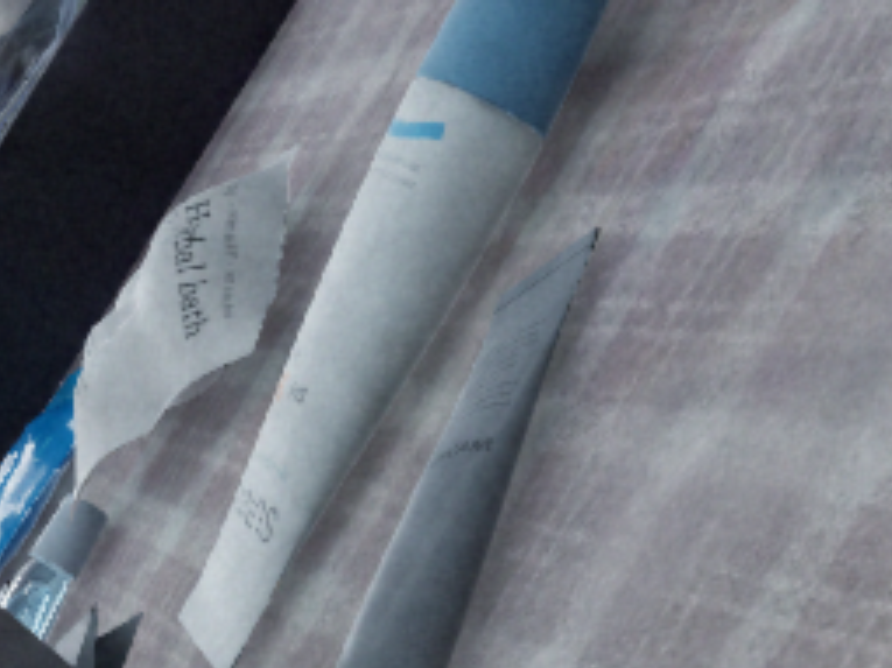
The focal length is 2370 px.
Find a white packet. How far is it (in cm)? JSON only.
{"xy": [229, 260], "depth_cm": 52.6}
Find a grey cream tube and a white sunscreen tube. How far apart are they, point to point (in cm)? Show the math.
Grey cream tube: at (449, 540), depth ≈ 36.7 cm
White sunscreen tube: at (393, 260), depth ≈ 43.2 cm
Difference in the image plane ≈ 5.5 cm
Depth difference = 43.2 − 36.7 = 6.5 cm
Straight-line distance = √(difference in the image plane² + depth difference²) = √(5.5² + 6.5²) = 8.5 cm
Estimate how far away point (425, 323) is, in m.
0.434
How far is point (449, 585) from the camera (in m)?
0.364
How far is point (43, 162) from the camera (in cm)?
64.8
